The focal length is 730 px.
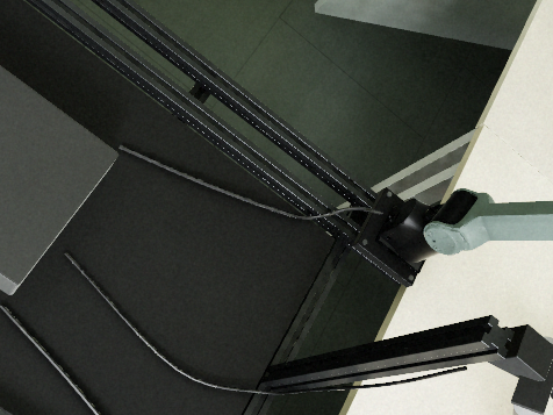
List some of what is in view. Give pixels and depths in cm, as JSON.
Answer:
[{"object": "thin dark cable", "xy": [13, 317], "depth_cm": 95.4}]

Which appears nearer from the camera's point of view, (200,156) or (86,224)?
(86,224)

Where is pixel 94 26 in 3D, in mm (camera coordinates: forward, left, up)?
(1107, 275, 274)

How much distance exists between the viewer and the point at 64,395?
961 millimetres

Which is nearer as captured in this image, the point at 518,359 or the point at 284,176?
the point at 518,359

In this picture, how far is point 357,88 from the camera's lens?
2.298 metres

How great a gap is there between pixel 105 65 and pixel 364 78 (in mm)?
1330

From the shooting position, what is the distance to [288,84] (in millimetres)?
2188

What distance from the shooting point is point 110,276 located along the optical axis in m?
1.033

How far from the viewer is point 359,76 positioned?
231.7cm

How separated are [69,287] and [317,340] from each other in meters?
1.088

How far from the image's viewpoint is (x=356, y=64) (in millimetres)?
2325

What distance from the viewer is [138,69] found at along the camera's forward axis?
111.9cm

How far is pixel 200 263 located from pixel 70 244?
0.193m

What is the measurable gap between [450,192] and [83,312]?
702mm

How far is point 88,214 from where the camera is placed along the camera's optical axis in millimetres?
1045

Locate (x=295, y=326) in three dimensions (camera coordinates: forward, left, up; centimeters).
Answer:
(114.4, -3.0, -18.5)
